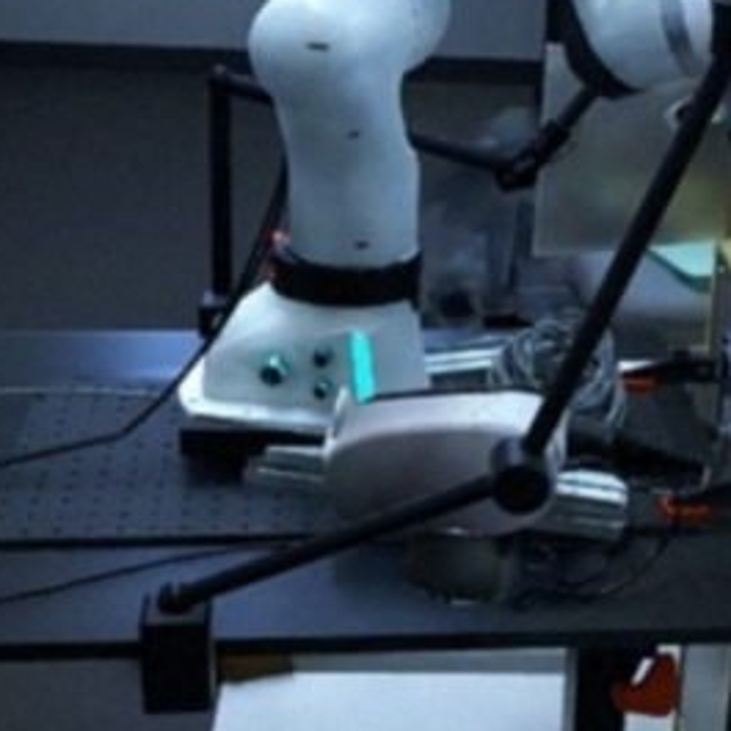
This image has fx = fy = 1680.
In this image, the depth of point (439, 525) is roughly one hundred thirty centimetres.
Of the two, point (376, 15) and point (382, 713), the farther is point (382, 713).
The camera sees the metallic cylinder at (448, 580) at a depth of one hundred thirty-two centimetres.
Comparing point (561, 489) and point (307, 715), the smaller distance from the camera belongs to point (561, 489).
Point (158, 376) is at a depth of one hundred seventy-one centimetres.
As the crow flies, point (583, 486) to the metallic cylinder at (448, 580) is fifteen centimetres.
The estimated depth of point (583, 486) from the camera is one hundred thirty-nine centimetres.
